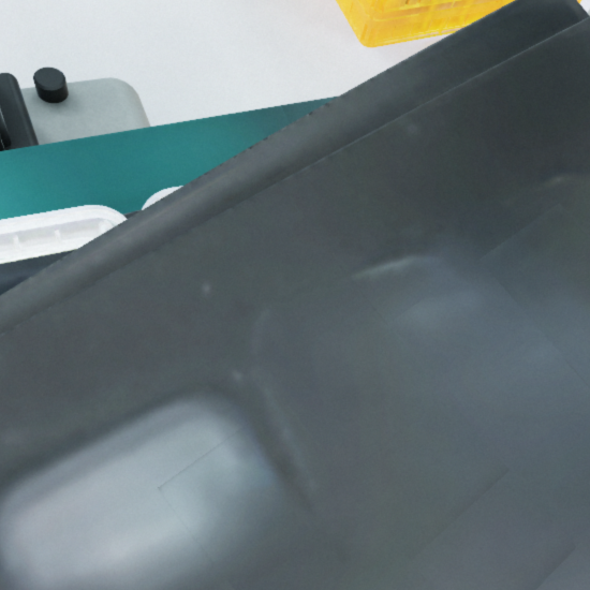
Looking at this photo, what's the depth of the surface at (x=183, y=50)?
133.6 cm
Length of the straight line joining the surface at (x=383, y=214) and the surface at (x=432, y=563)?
11.9 cm
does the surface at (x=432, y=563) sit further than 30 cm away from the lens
no
